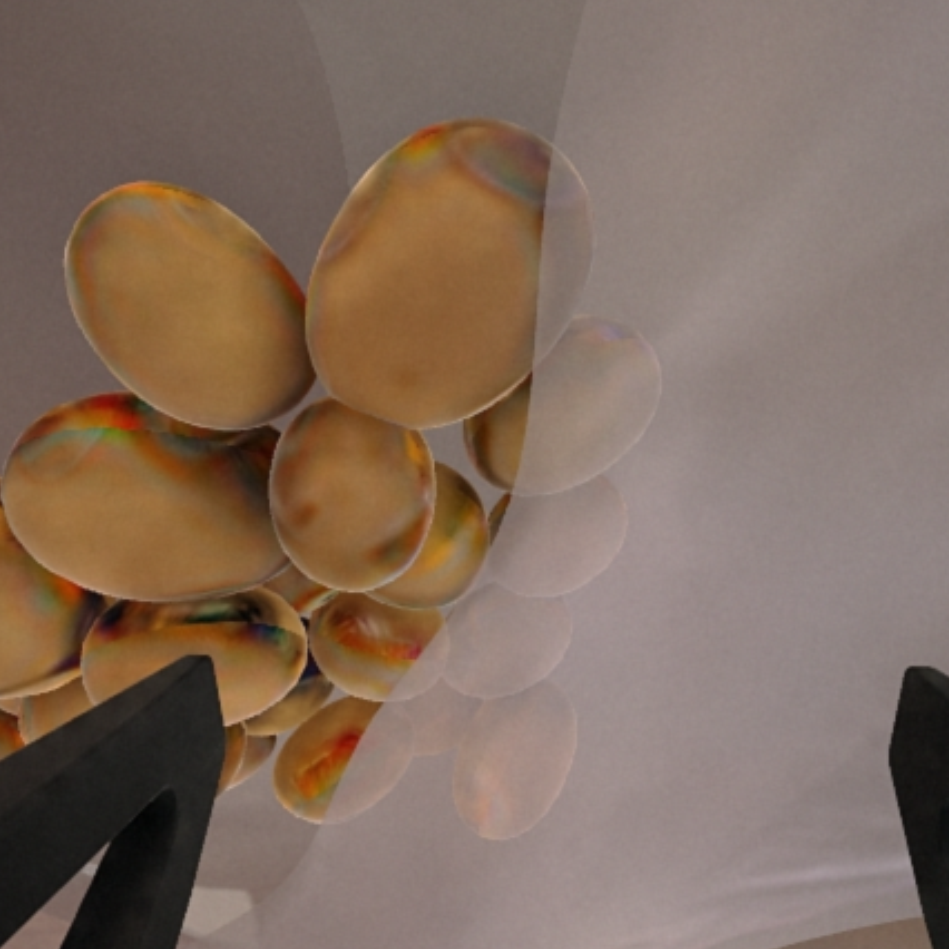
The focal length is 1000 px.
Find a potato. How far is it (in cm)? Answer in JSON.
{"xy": [208, 292], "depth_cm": 21.0}
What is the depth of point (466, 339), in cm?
20.7
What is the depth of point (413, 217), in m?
0.19
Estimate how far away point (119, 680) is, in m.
0.26
